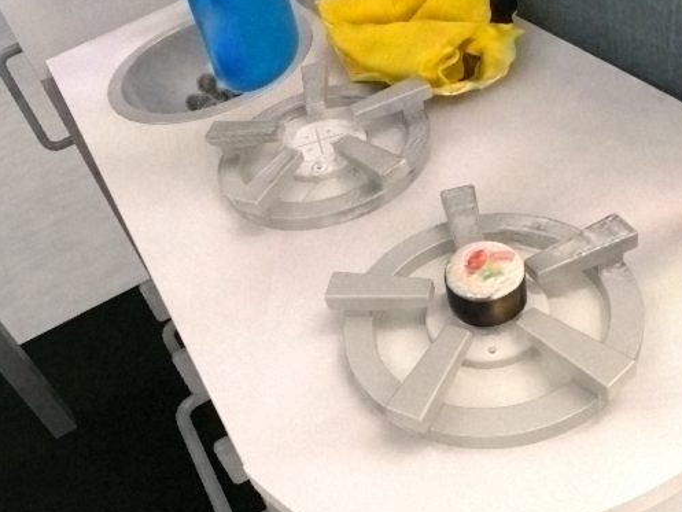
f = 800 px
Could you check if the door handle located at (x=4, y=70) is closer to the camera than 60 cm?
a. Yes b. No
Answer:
b.
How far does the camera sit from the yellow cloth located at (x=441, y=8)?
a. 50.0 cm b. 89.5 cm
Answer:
a.
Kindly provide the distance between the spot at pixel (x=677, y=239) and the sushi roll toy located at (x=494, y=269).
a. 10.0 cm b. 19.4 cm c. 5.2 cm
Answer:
a.
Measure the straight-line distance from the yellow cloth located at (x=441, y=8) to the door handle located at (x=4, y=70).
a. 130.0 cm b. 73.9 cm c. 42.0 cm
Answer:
c.
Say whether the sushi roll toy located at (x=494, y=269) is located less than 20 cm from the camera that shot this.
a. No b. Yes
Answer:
a.
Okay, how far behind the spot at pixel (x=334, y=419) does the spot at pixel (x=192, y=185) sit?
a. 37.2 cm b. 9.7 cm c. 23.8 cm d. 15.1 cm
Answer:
d.
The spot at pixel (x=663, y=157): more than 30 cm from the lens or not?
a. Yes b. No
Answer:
a.
